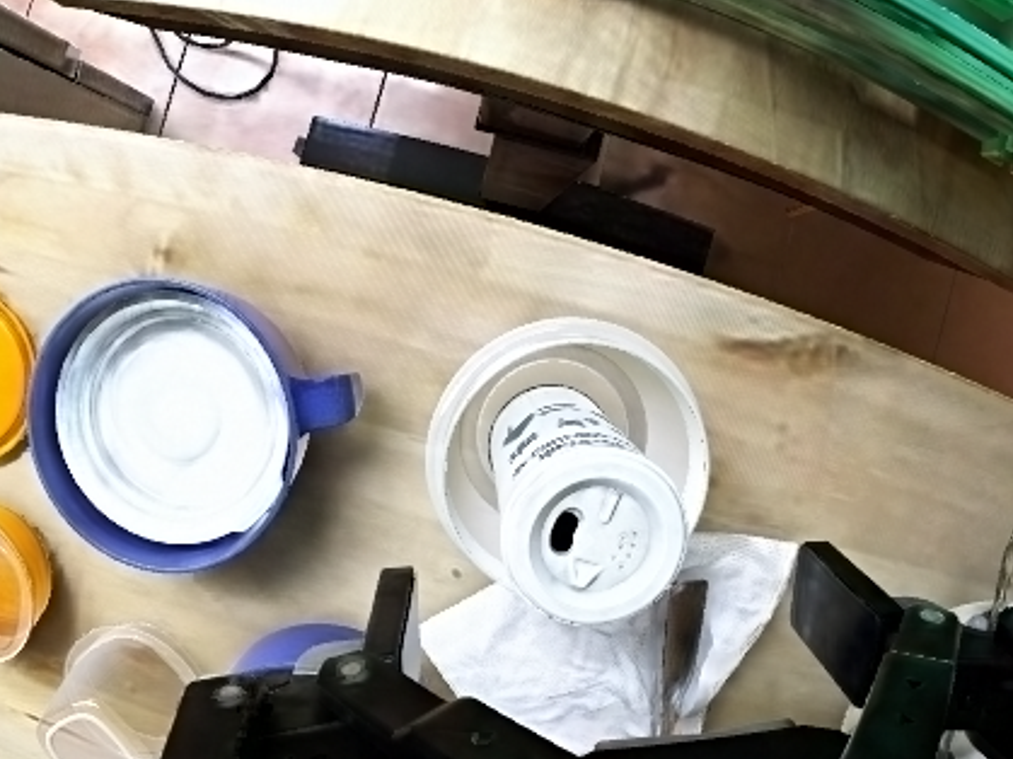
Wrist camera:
> Tell me if the white container at (595, 484) would slide into a 6 centimetres opening without touching the sides. Return a boolean.
True
